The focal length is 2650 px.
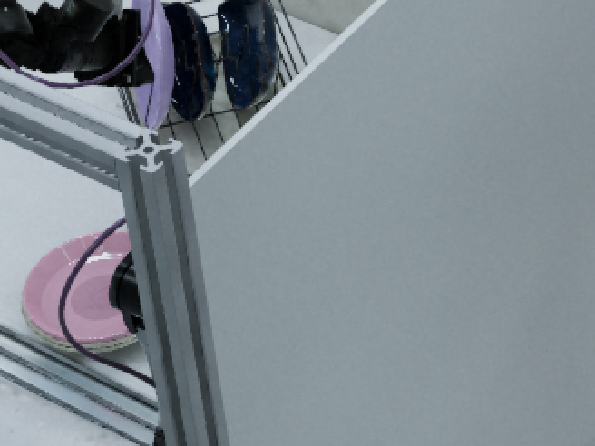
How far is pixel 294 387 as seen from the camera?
2481 millimetres

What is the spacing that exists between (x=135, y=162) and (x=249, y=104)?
154.9 centimetres

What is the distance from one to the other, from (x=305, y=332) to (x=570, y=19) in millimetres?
467

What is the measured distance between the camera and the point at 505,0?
8.366 ft

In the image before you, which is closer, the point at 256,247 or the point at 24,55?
the point at 256,247

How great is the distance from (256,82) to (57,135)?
154.8 cm

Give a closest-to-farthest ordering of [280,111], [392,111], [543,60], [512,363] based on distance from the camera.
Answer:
[280,111] → [392,111] → [543,60] → [512,363]

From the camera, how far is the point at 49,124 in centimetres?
210.8

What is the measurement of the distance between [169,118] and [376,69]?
4.348 feet

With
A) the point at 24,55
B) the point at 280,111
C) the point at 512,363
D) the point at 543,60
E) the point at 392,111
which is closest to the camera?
the point at 280,111

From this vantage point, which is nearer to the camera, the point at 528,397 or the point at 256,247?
the point at 256,247

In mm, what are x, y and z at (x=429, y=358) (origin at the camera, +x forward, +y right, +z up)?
(2700, 134, -138)

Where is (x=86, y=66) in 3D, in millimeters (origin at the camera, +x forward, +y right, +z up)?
(3309, -264, 196)

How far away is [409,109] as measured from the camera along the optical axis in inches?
97.18

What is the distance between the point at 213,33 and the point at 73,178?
301mm

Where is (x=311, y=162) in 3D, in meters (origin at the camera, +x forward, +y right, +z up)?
(2.352, 0.012, 0.054)

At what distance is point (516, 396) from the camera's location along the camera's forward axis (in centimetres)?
292.1

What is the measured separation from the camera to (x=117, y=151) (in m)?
2.077

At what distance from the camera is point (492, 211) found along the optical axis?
8.852 feet

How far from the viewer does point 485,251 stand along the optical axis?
8.919 ft

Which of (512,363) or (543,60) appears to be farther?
(512,363)

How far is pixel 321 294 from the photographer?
8.068 ft

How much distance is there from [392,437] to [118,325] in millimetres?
755
